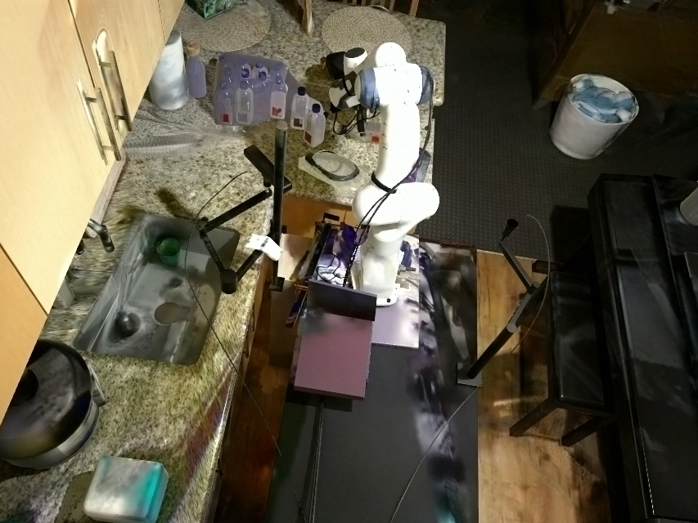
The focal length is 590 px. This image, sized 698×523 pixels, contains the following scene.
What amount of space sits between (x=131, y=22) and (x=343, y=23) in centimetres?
132.0

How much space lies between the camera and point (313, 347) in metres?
1.70

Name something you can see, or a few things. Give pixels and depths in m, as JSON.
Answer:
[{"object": "placemat", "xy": [243, 20], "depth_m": 2.372}, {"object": "white cylindrical container", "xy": [596, 101], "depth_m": 3.413}]

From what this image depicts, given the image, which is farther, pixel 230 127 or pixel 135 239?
pixel 230 127

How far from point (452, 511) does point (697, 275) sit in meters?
1.29

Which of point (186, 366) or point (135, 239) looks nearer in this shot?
point (186, 366)

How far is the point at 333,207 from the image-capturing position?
7.160 feet

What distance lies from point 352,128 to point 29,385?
134.5cm

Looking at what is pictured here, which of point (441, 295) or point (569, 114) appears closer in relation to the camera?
point (441, 295)

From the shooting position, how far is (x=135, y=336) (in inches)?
77.25

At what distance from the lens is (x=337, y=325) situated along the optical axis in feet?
5.71

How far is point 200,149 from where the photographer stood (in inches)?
84.47

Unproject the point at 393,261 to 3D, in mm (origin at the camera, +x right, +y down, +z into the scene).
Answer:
(139, 1, 1867)

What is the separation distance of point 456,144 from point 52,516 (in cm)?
282.4

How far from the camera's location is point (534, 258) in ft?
10.35

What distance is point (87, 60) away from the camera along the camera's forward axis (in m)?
1.11

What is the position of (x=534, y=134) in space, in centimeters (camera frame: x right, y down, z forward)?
(114.1, -78.3, 365.8)

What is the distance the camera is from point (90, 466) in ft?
5.03
